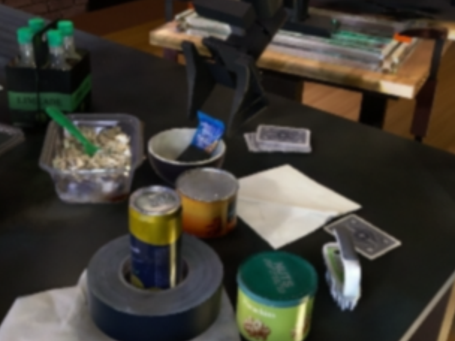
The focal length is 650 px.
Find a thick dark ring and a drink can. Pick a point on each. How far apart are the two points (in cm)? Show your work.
Thick dark ring: pixel (129, 319), depth ≈ 68.1 cm
Drink can: pixel (157, 266), depth ≈ 69.7 cm
Difference across the image ≈ 6.0 cm
Depth difference = 69.7 − 68.1 = 1.6 cm
Distance = √(difference across the image² + depth difference²) = √(6.0² + 1.6²) = 6.2 cm
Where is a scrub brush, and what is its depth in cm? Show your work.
Location: (339, 260)
Opposite edges: (335, 227), (349, 305)
Apparent size = √((349 − 335)² + (305 − 227)²) = 79 px
True size ≈ 9.8 cm
Distance = focal length × true size ÷ apparent size = 650 × 9.8 ÷ 79 = 80.6 cm
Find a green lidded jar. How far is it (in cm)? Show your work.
Location: (273, 332)
Opposite edges: (236, 314), (309, 325)
Apparent size = √((309 − 236)² + (325 − 314)²) = 74 px
True size ≈ 8.0 cm
Distance = focal length × true size ÷ apparent size = 650 × 8.0 ÷ 74 = 70.3 cm
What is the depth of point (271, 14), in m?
0.937
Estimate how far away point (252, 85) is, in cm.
94.9
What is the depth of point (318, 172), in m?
1.044
